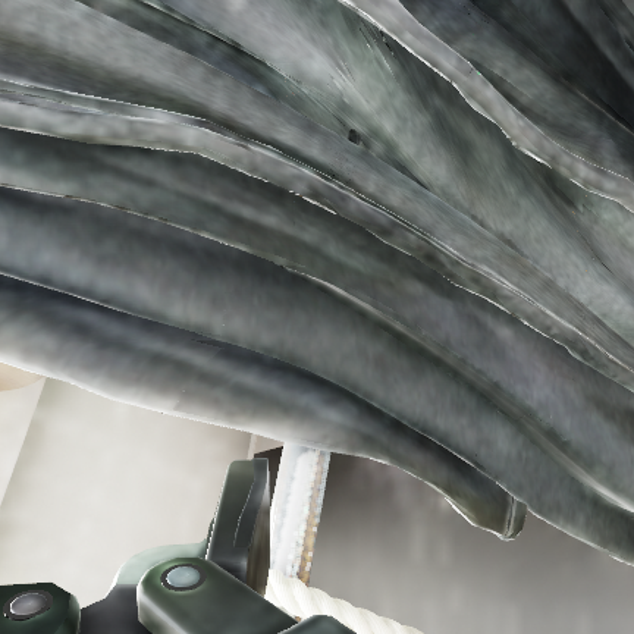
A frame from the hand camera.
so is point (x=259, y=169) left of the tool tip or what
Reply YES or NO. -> YES.
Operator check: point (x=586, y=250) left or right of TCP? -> right
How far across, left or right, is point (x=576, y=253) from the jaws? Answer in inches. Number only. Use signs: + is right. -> 3.9
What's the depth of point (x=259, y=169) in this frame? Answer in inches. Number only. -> 12.3
